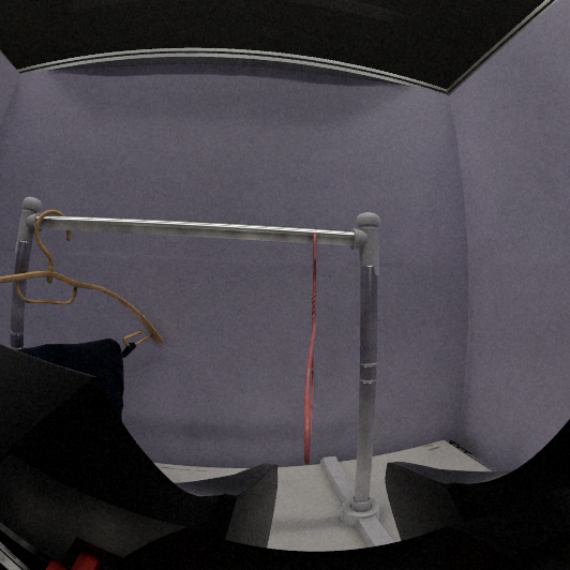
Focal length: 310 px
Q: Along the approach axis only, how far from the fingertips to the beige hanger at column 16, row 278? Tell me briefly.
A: Around 15.1 centimeters forward.
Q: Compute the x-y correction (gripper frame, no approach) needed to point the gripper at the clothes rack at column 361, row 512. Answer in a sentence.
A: The alignment correction needed for the clothes rack at column 361, row 512 in the gripper's frame is 6.1 centimeters to the right and 33.7 centimeters down.
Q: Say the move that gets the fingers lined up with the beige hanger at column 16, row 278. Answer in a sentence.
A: Go 36.8 centimeters to the left and 2.4 centimeters up.
